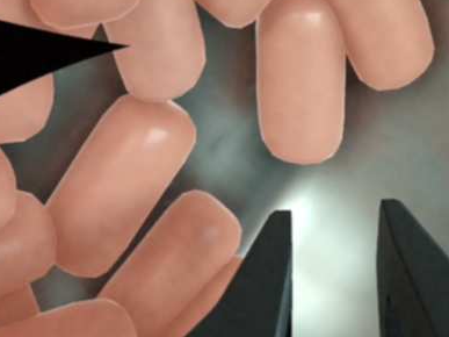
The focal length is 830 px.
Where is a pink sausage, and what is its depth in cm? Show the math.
Pixel: (288, 90)
Opposite edges: (256, 73), (345, 71)
Span in the image = √((345 - 256)² + (73 - 71)²) = 89 px
Real span ≈ 1.9 cm
Depth = focal length · real span / span in the image = 830 · 1.9 / 89 = 17.7 cm
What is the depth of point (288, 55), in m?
0.170
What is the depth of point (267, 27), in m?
0.170
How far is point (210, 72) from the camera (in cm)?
18.1
